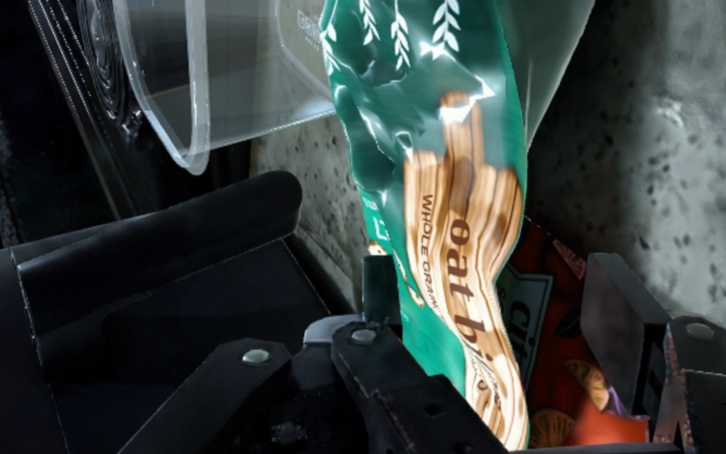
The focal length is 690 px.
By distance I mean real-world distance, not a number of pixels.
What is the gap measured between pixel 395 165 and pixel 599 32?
73mm

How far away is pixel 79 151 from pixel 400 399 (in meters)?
0.657

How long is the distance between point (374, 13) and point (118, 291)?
0.591 feet

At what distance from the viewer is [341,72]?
0.707 ft

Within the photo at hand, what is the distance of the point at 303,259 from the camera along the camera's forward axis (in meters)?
0.419

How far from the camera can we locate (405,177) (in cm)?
21.9

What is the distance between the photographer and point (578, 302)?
210 millimetres

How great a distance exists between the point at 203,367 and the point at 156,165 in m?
0.384

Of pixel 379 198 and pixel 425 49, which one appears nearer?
pixel 425 49

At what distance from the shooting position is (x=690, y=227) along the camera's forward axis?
18.1 centimetres

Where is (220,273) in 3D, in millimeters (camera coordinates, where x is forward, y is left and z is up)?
(385, 78, -26)

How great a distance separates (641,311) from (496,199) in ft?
0.217

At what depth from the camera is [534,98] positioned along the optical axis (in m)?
0.179

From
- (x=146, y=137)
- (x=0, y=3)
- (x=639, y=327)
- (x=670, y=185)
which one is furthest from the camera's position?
(x=0, y=3)

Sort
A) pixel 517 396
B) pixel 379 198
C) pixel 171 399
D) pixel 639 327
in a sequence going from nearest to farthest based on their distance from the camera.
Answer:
pixel 171 399 → pixel 639 327 → pixel 517 396 → pixel 379 198

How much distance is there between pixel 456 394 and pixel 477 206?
107mm

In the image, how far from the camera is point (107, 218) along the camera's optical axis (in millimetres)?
628

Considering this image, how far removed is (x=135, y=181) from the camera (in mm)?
591

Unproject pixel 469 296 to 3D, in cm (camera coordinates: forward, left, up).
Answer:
(20.6, -3.2, -2.1)

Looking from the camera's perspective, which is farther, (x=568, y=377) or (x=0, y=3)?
(x=0, y=3)

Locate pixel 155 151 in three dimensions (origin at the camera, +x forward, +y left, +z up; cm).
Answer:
(46.8, 13.6, 5.0)

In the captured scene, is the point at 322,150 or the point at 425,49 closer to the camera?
the point at 425,49

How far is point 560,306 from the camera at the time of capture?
0.708 ft
